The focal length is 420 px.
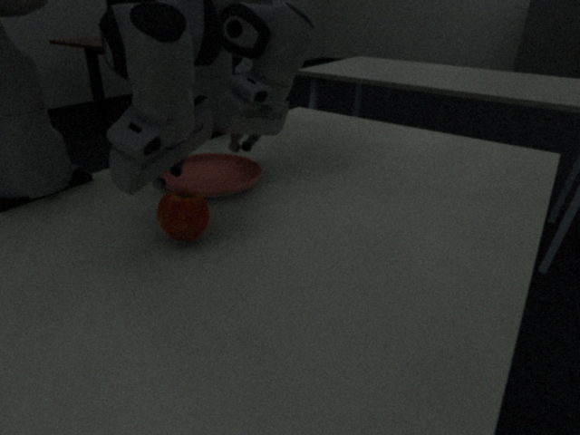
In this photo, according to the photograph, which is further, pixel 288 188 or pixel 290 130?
pixel 290 130

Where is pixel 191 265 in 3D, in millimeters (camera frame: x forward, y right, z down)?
(573, -133, 66)

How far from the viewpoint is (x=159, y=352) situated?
43.4 cm

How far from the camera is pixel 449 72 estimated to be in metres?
2.231

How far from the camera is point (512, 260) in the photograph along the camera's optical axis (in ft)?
2.001

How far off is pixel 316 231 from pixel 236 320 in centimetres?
23.4

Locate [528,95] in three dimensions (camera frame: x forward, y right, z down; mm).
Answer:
(1720, 974, -497)

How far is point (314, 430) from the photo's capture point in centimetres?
36.1

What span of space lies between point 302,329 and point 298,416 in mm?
110

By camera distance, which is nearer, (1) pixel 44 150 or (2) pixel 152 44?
(2) pixel 152 44

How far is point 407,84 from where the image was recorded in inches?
73.49

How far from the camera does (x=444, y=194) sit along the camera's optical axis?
812 millimetres

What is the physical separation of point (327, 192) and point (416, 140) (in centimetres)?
43.8

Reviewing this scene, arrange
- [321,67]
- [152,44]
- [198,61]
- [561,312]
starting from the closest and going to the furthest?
[152,44] → [198,61] → [561,312] → [321,67]

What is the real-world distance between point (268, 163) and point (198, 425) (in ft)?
2.111

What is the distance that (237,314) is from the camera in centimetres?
48.8

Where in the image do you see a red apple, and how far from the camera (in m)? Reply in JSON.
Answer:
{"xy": [186, 207], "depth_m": 0.588}

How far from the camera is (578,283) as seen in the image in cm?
189.1
